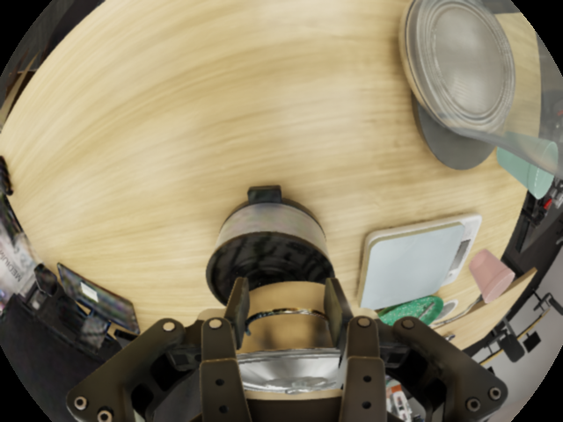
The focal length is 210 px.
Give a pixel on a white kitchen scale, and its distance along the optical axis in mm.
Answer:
[386,264], 243 mm

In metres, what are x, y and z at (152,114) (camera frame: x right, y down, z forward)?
(-0.129, -0.097, 0.174)

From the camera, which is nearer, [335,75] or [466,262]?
[335,75]

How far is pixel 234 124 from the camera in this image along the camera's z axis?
18.4cm

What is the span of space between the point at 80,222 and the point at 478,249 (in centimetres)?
69.8

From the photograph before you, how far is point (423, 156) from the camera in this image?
7.72 inches

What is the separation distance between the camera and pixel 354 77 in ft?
0.527

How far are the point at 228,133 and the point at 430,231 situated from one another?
0.835 feet

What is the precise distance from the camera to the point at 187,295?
0.315m

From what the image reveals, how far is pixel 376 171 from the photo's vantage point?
0.208 metres

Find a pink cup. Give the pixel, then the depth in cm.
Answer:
[482,262], 25.8 cm

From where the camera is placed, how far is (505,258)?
78.0 centimetres

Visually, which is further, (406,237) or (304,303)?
(406,237)

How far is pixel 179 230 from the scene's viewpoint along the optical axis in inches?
9.67

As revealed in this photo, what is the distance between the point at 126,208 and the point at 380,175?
0.310 meters

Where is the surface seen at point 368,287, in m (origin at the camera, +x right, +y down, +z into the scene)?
(0.119, 0.105, 0.265)

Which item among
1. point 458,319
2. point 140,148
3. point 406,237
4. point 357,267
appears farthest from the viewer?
point 458,319

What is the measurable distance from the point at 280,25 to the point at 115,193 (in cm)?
26.5

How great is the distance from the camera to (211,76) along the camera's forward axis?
0.525 ft
